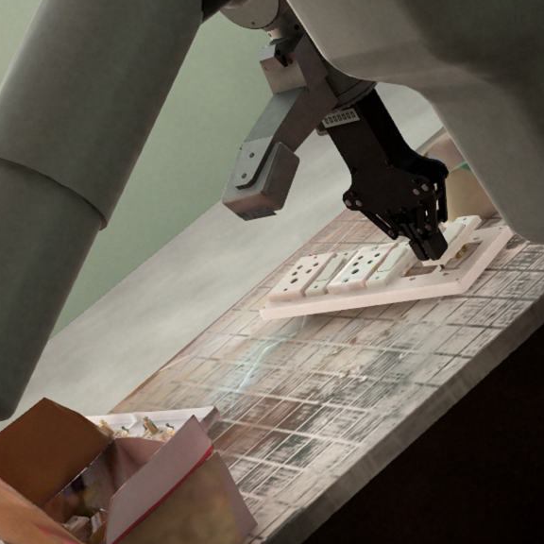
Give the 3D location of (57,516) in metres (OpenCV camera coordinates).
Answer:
(-0.158, 0.180, 1.558)

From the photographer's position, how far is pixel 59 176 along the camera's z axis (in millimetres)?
1169

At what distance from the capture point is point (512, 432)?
2.045m

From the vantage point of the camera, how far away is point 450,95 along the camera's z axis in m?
1.346

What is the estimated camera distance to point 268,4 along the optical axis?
1.516 metres

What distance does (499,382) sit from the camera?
2.037 m

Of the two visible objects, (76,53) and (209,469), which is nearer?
(76,53)

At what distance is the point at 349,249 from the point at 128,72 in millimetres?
707

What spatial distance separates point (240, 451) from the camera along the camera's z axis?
161.3 centimetres

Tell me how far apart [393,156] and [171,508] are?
1.089ft

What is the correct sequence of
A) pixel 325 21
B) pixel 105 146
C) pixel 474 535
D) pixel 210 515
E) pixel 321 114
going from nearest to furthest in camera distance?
pixel 105 146 < pixel 325 21 < pixel 210 515 < pixel 321 114 < pixel 474 535

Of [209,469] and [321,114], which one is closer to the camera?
[209,469]

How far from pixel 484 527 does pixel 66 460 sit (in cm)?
59.3

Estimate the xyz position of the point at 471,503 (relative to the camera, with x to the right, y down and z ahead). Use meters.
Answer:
(0.191, 0.222, 2.026)

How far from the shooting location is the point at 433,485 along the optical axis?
6.583ft

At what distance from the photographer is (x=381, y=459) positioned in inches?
58.19

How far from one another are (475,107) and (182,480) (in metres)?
0.327

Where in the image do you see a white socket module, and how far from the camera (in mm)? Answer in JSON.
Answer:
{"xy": [352, 271], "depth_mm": 1733}

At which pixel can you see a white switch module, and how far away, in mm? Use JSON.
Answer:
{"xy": [399, 256], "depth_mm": 1706}
